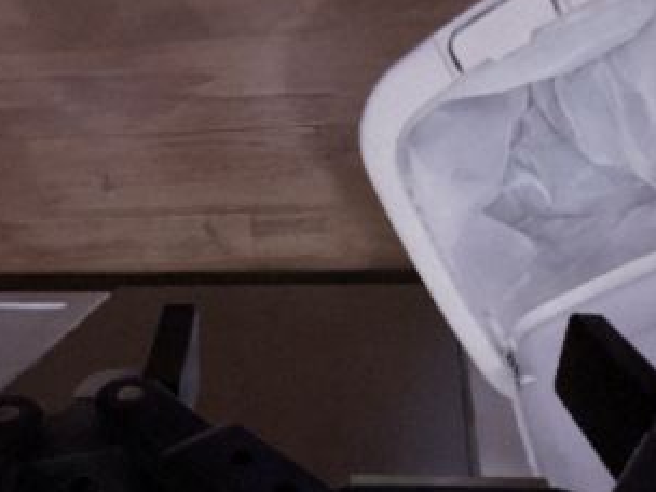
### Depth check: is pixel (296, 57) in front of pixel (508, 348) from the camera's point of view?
Nope

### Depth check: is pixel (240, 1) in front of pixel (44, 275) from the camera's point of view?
Yep

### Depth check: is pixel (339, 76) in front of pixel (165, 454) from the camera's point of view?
Nope

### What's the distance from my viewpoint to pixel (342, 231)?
Approx. 126.9 centimeters

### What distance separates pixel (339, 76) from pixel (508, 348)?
Approx. 64.1 centimeters

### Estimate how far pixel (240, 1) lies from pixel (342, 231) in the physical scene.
Approx. 42.2 centimeters

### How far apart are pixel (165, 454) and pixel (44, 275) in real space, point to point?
Approx. 140.5 centimeters

